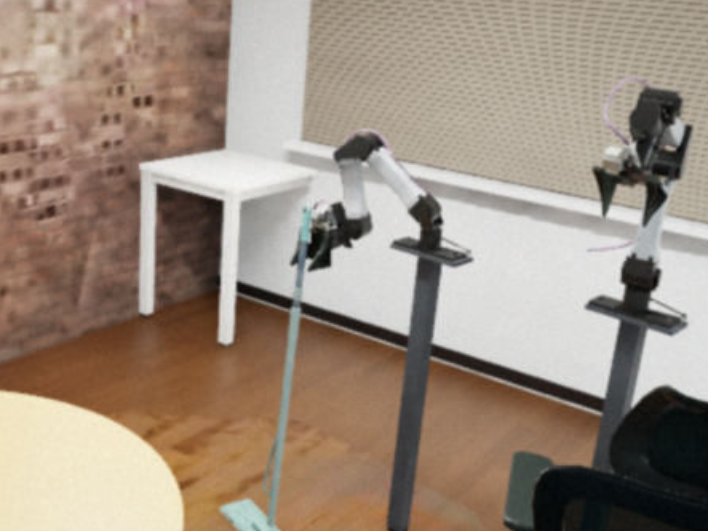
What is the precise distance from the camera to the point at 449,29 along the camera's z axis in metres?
3.853

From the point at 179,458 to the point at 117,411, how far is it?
428mm

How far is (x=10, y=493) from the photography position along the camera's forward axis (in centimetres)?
163.0

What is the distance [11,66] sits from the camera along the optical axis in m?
3.503

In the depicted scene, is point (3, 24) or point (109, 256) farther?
point (109, 256)

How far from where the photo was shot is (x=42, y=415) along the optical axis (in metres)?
1.921

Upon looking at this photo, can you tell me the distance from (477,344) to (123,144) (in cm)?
184.8

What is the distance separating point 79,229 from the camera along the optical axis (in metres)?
3.996

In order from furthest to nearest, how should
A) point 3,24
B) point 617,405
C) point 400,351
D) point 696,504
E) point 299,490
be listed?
1. point 400,351
2. point 3,24
3. point 299,490
4. point 617,405
5. point 696,504

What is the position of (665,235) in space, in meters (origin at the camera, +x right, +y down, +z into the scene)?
(1.211, -0.115, 3.580)

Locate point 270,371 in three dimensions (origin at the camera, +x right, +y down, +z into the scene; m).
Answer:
(-0.367, 0.469, 3.988)

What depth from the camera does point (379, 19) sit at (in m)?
4.028

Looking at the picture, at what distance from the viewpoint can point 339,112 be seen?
4.245 meters

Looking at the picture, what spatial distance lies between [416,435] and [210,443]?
91.2 cm

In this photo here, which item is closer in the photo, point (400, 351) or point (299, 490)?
point (299, 490)

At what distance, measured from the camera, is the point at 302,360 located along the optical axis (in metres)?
4.135

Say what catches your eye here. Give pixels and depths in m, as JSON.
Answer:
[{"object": "mop", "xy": [248, 522], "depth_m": 2.858}]

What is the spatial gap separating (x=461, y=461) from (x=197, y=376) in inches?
47.22
